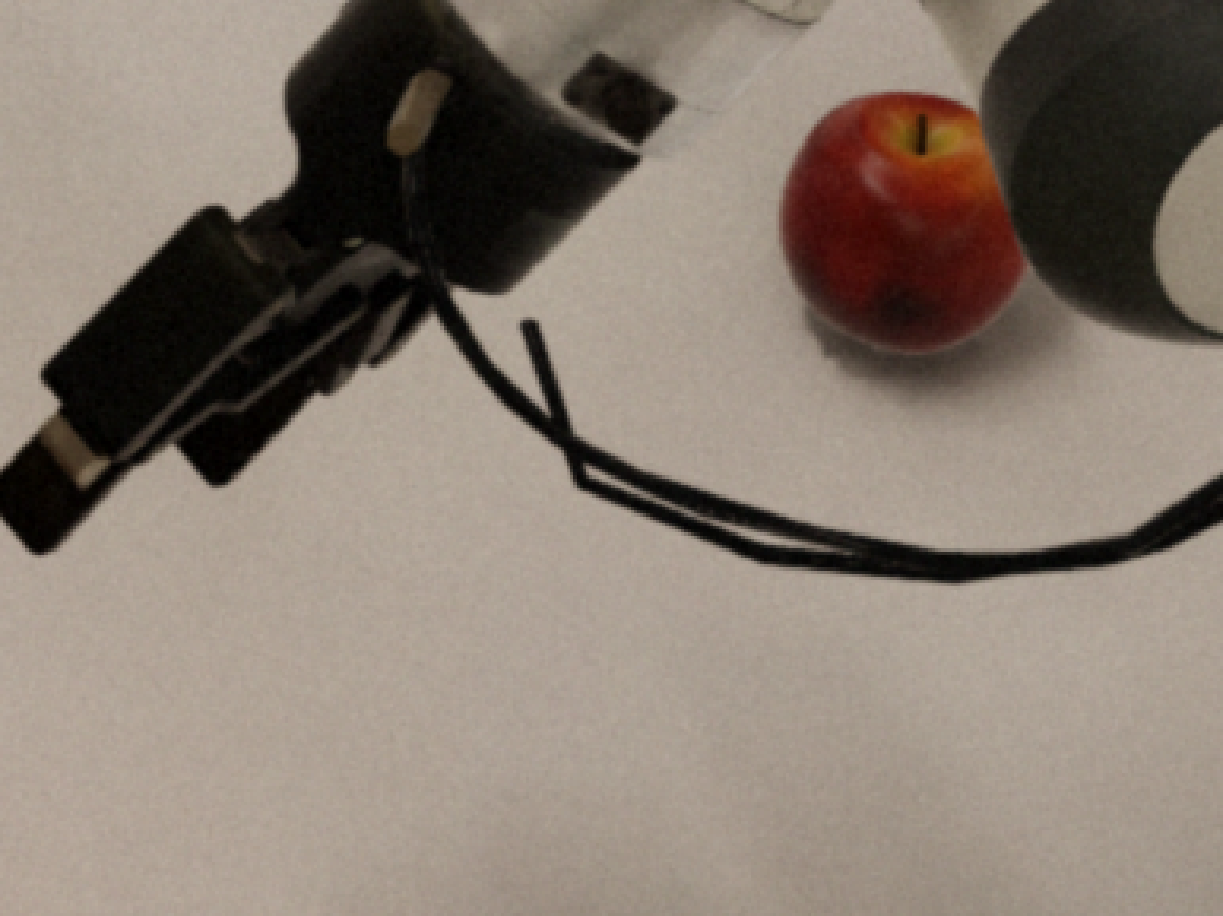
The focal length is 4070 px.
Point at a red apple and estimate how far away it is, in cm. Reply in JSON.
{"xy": [898, 169], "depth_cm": 129.1}
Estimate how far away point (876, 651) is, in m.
1.241
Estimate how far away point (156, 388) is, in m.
0.918
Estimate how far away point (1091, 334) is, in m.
1.339
